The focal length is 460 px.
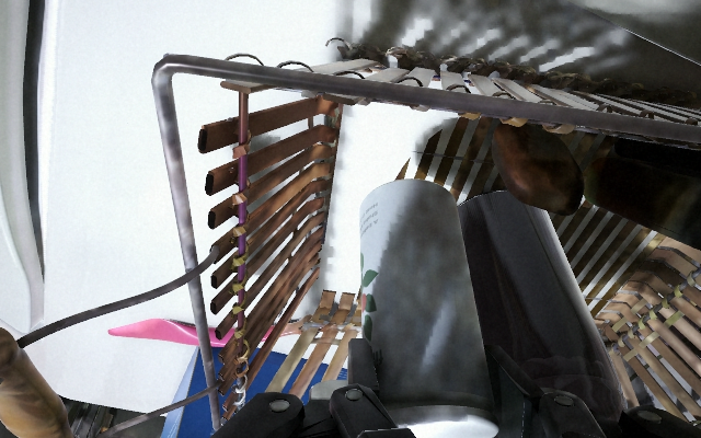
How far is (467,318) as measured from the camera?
0.150 m

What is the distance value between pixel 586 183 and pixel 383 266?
0.481ft

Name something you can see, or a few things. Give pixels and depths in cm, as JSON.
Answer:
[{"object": "pink plastic utensil", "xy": [157, 326], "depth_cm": 36.3}, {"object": "brown slatted basket", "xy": [674, 128], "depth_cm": 12.3}]

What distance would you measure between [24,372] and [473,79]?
19.0 cm

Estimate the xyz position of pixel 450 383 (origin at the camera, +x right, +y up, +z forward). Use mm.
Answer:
(29, -48, 133)

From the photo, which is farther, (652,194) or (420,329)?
(652,194)

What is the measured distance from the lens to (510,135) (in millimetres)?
213

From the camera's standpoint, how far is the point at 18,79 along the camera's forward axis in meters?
0.255

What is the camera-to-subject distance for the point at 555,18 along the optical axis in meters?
0.197

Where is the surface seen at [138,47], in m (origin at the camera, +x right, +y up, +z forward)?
(-0.096, 0.078, 0.208)

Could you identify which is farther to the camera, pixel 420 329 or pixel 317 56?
pixel 317 56

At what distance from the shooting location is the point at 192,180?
0.262m

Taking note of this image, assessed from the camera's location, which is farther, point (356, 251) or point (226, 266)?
point (356, 251)

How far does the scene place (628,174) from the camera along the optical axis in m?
0.217

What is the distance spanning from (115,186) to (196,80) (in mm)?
91

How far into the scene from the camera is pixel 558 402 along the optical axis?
11.6 cm

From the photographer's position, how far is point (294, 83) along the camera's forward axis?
0.373 ft

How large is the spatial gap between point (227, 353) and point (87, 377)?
0.290 metres
